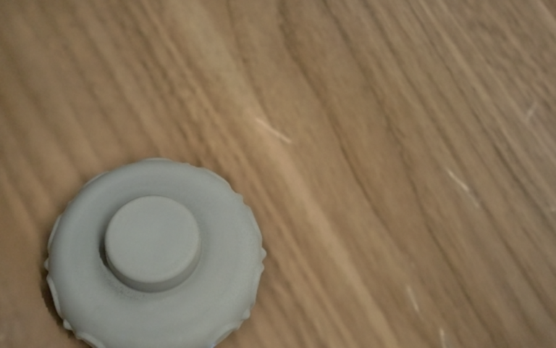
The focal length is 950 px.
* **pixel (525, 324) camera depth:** 279 mm
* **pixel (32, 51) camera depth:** 311 mm
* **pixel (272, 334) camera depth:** 274 mm
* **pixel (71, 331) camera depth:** 272 mm
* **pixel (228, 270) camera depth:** 264 mm
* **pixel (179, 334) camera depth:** 256 mm
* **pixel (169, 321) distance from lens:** 257 mm
